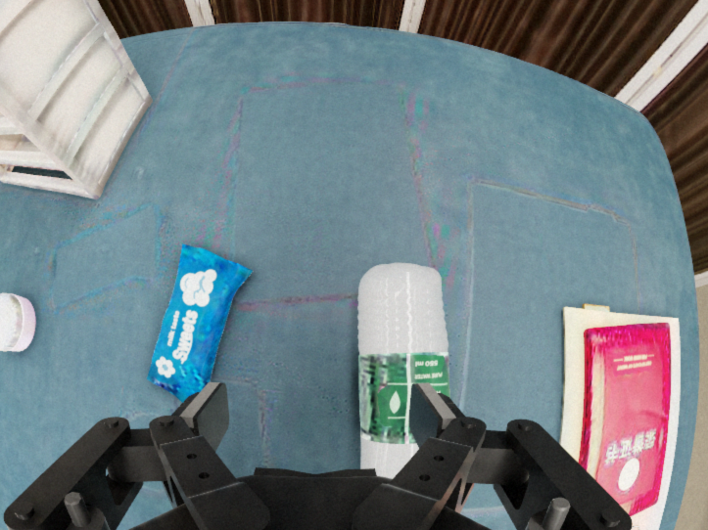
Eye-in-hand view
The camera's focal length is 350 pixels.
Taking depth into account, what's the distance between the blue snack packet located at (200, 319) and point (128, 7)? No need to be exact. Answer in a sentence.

It's about 94 centimetres.

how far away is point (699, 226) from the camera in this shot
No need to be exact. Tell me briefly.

57 centimetres or so.

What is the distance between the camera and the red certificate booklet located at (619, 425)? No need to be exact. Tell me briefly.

26 centimetres or so.

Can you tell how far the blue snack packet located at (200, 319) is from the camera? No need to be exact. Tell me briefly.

Estimated at 25 centimetres.

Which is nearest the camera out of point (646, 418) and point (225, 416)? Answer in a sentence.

Point (225, 416) is in front.

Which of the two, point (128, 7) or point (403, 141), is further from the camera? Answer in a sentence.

Point (128, 7), it's more distant.

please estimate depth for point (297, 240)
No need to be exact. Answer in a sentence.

I'd say 29 centimetres.

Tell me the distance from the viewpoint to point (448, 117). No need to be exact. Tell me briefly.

35 centimetres or so.

